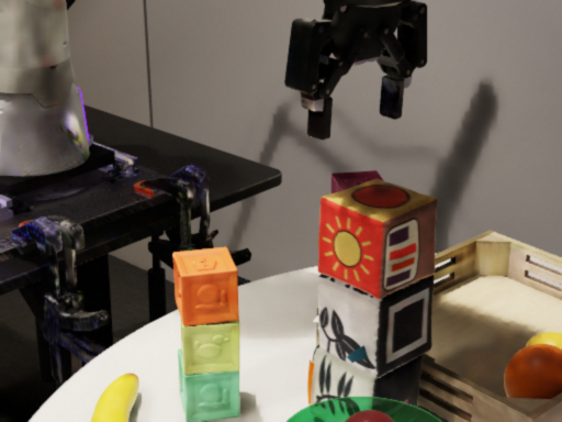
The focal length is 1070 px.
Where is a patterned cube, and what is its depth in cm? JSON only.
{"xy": [367, 344], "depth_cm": 95.9}
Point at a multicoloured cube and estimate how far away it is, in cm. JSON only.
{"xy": [371, 218], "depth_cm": 92.0}
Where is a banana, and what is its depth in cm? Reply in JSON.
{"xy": [127, 387], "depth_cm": 105.3}
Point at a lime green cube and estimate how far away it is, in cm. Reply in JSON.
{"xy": [214, 345], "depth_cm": 102.2}
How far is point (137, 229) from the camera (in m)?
1.35
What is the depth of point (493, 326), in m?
1.21
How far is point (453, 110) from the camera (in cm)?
212.2
